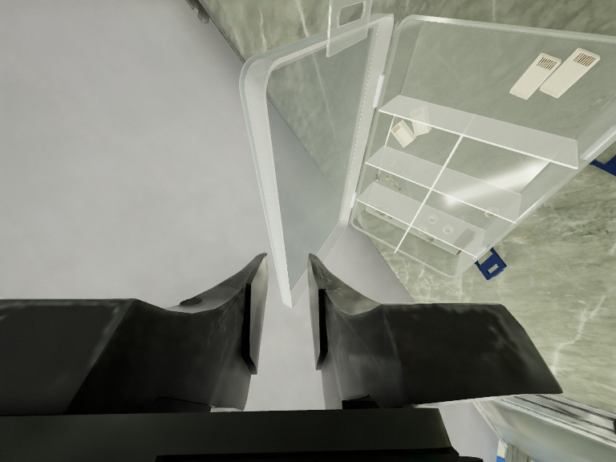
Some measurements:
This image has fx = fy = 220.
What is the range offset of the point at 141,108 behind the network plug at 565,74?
About 111 mm further away.

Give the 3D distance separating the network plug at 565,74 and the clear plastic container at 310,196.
Estimated: 167 mm.

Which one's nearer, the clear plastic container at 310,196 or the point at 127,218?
The clear plastic container at 310,196 is closer to the camera.

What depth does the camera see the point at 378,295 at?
Approximately 375 mm.

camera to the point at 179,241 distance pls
Approximately 234 mm.

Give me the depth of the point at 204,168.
It's 262 mm away.

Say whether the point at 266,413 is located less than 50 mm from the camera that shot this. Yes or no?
yes

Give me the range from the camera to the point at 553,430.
Estimated at 355 mm.

